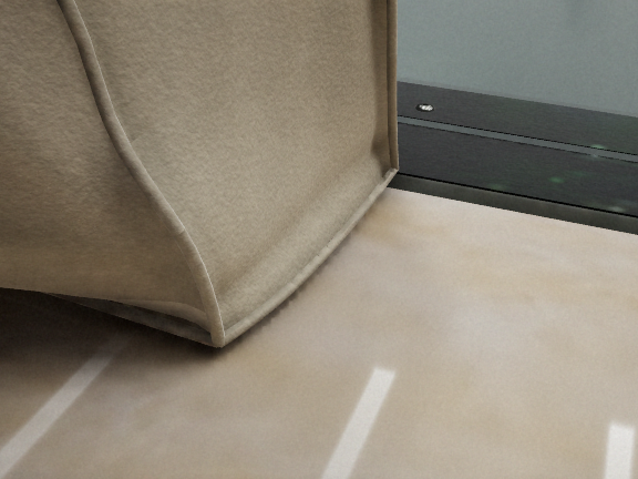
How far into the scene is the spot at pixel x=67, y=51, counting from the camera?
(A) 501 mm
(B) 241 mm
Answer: B
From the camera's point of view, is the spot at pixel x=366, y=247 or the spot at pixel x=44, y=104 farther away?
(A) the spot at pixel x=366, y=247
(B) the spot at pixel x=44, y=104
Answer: A
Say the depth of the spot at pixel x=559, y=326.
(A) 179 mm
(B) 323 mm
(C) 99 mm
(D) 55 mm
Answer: B
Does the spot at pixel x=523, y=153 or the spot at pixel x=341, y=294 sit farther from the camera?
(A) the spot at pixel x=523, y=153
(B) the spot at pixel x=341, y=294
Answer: A
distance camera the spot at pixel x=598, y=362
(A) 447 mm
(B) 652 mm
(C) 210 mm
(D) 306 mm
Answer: D
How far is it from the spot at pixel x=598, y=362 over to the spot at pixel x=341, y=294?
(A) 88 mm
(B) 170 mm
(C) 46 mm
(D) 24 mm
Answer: A
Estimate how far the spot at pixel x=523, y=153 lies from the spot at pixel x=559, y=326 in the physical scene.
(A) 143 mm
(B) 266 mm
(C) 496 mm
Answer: A
